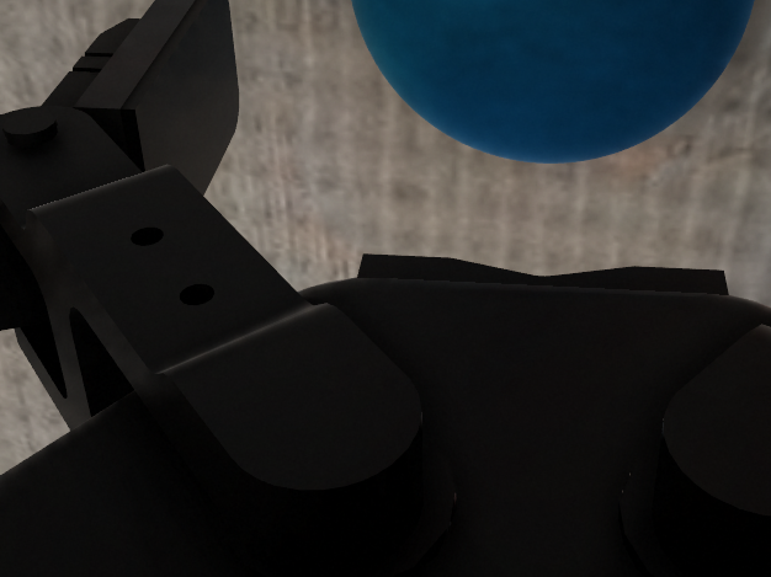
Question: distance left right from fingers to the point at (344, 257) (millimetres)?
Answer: 42 left

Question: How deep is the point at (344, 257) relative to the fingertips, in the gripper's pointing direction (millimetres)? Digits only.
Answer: 55

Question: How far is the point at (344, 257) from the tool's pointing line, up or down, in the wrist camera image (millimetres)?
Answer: 80 down

